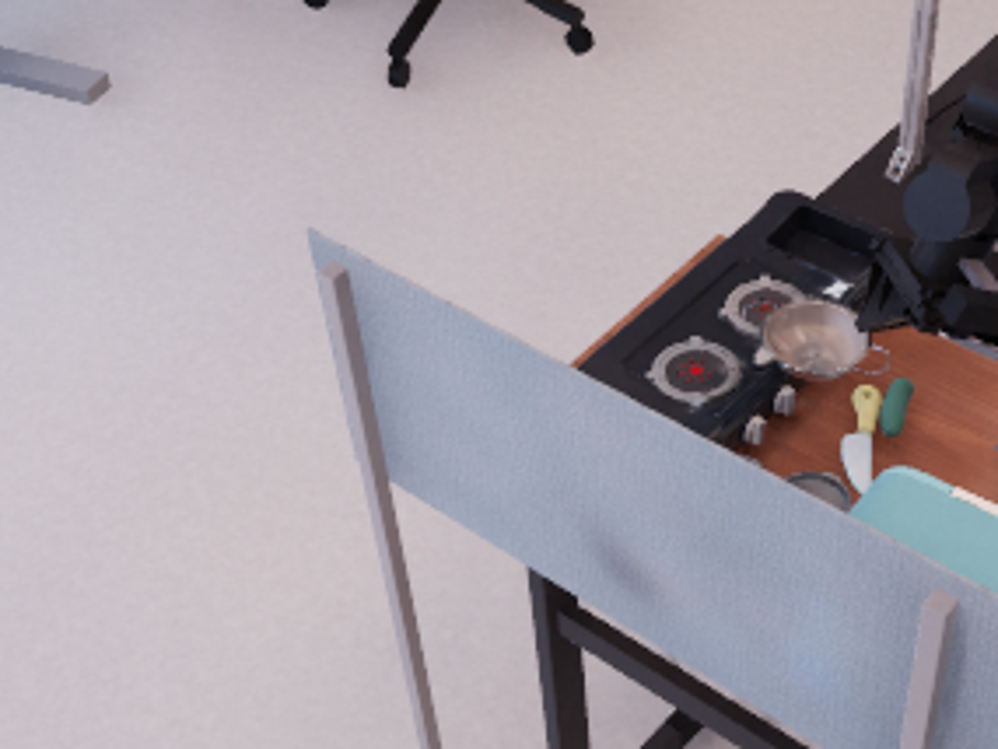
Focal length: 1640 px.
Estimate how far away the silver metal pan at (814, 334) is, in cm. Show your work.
Actual size ≈ 9.9 cm
Edges: (759, 341), (871, 341)
Size in pixels = 871 - 759 = 112 px
Depth = focal length * actual size / size in pixels = 1640 * 9.9 / 112 = 145.0 cm
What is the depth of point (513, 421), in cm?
141.0
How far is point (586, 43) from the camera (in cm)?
323.2
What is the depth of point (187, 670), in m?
2.247
